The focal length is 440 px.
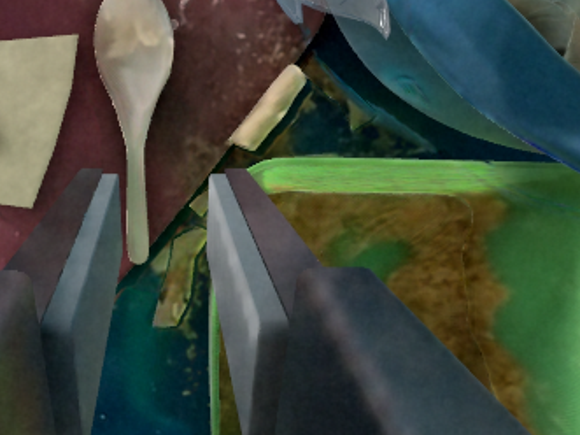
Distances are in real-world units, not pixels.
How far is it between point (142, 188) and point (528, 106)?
0.388 ft

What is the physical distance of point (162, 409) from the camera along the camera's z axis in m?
0.173

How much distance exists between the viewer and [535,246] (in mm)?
183

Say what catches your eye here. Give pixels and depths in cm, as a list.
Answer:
- spoon (142, 14): 16.8 cm

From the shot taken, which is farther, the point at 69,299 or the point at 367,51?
the point at 367,51

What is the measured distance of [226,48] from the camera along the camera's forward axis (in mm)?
182

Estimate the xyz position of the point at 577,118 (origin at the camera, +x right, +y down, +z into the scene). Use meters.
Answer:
(0.055, -0.020, 0.108)

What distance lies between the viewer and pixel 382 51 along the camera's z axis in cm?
15.1

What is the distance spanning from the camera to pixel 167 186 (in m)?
0.172

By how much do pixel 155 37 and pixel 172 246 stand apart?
8.5 centimetres

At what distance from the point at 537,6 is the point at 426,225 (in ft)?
0.302

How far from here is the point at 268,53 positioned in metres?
0.187

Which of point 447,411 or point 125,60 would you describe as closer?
point 447,411

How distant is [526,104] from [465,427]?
9.6cm

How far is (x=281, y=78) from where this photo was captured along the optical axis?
18.0 centimetres

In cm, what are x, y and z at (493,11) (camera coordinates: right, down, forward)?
(3.7, -4.1, 10.3)

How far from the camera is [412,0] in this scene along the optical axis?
0.331ft
